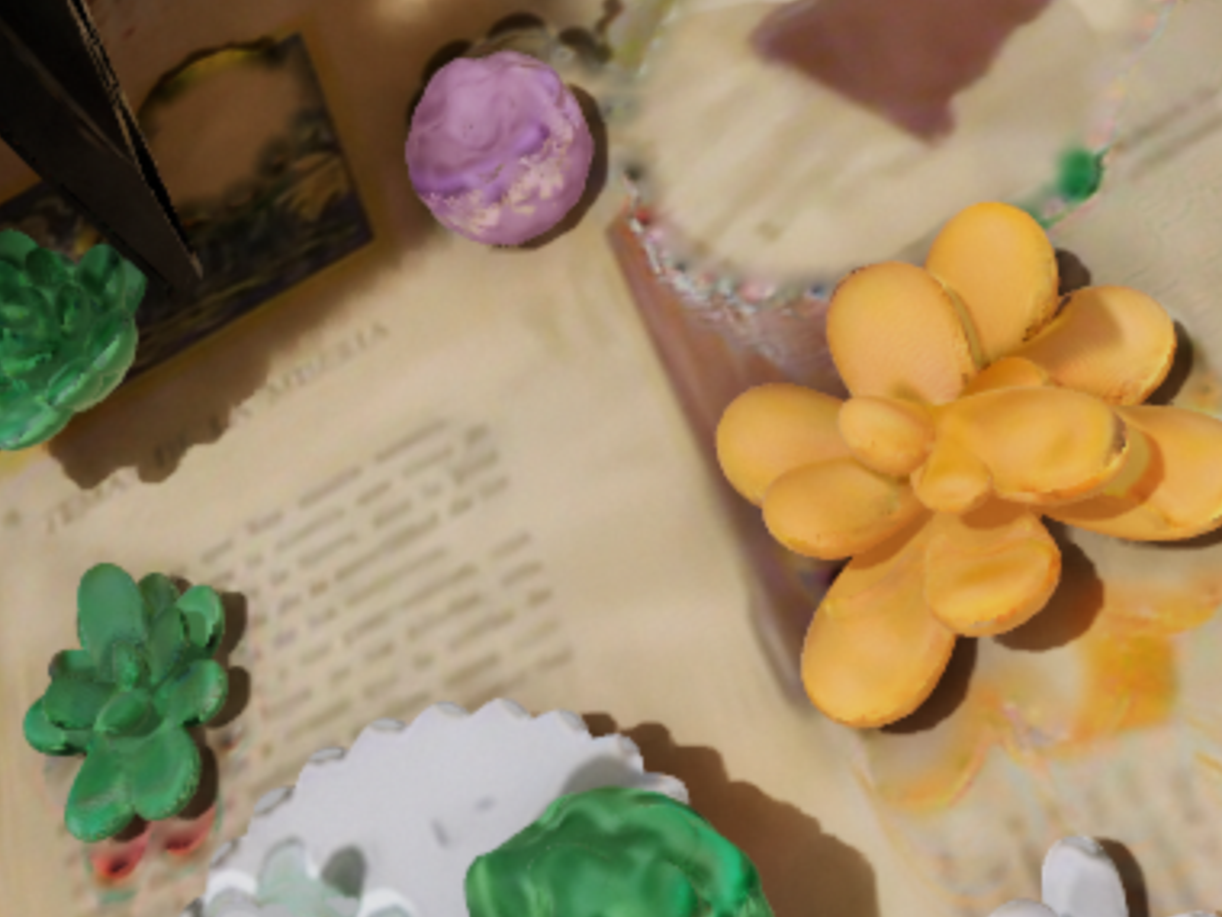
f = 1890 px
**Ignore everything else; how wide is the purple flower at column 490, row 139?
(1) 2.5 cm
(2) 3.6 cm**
1

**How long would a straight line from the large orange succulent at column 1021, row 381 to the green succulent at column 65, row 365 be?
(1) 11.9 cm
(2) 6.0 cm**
1

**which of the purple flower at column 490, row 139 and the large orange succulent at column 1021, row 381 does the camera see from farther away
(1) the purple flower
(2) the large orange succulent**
1

